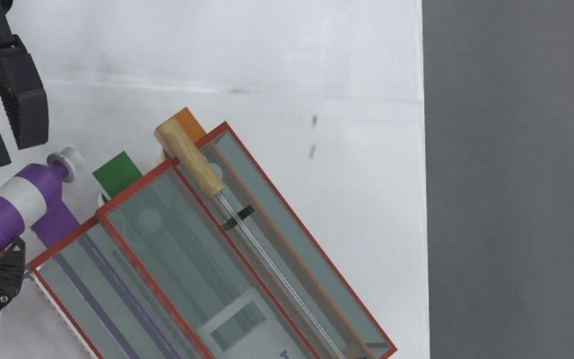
sensor-to-long rod seen at <169, 128> distance:
926mm
sensor-to-spot at pixel <244, 24> distance:
1194mm
sensor-to-spot at pixel <10, 62> distance:
791mm
sensor-to-spot at pixel <432, 199> distance:
2023mm
sensor-to-spot at pixel <550, 55> distance:
2135mm
